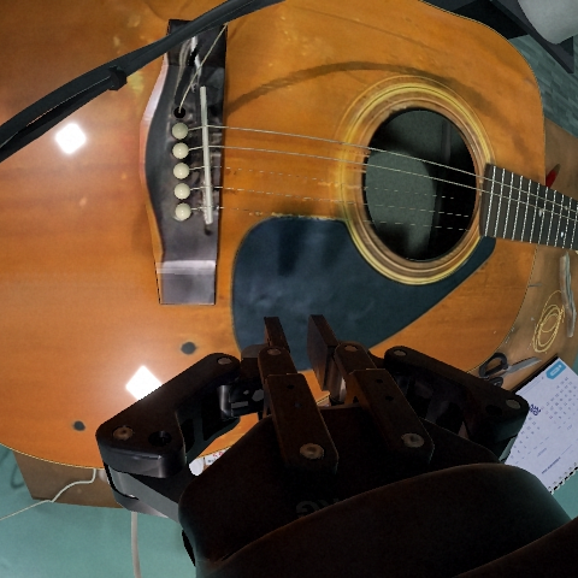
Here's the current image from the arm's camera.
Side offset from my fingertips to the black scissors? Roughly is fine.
36 cm right.
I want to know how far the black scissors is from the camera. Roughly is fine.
Approx. 41 cm.
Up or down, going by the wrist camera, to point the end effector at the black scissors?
Down.
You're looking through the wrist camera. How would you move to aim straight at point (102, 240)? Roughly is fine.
10 cm left, then 4 cm up.
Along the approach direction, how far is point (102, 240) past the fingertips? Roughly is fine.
Approx. 2 cm.
